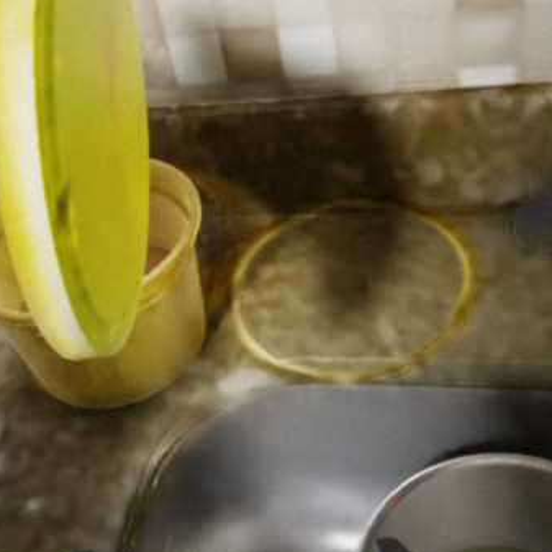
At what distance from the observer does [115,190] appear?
0.202m

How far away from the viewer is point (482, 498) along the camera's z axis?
14.63 inches

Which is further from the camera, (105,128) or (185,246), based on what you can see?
(185,246)

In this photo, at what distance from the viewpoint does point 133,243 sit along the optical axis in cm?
22.4

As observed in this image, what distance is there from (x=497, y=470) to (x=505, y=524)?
0.042 meters

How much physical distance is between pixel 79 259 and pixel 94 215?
1.7 centimetres

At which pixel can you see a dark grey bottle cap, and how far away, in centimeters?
[541,218], 41.1 centimeters

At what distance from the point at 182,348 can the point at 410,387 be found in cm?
10.9

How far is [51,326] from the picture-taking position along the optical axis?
170 millimetres

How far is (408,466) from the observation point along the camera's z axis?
0.418 metres

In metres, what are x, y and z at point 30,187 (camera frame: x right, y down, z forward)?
(-0.046, -0.016, 0.148)

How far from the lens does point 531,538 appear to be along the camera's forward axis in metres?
0.385

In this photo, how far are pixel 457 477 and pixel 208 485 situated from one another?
0.123m

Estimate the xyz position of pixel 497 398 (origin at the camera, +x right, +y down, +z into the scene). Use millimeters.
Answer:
(102, 57, 376)

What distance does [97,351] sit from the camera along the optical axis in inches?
7.32

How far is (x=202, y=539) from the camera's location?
40.8 centimetres

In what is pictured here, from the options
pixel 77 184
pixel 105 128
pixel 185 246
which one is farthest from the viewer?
pixel 185 246

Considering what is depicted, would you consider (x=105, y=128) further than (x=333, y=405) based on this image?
No
